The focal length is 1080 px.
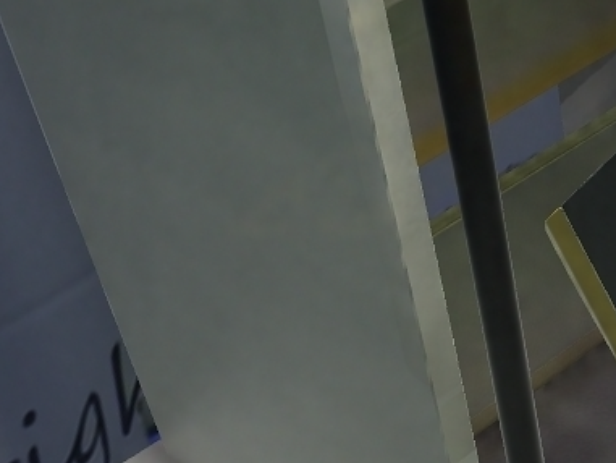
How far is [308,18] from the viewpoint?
0.862 ft

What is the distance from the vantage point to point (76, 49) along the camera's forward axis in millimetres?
402

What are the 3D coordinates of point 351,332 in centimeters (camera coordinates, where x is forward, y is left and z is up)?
(32.5, -1.3, -3.0)

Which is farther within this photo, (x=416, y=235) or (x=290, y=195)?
(x=290, y=195)

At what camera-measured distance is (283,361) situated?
38.1 centimetres

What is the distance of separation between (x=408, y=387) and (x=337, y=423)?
0.062 m

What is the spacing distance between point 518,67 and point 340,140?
0.200 metres

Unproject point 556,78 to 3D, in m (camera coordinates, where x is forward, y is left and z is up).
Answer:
(0.471, -0.108, 0.066)

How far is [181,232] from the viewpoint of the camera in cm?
40.3

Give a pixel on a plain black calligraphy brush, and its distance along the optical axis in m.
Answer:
[453, 41], 0.222 m

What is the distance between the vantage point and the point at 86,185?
0.472 m

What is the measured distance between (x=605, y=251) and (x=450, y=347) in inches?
5.51

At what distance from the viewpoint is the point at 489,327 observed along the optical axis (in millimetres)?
259

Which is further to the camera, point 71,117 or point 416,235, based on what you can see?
point 71,117

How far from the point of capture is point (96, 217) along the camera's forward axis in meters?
0.483

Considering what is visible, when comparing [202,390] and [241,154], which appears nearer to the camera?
[241,154]

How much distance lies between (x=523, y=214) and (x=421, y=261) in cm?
24.0

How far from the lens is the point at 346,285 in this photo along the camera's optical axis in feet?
1.028
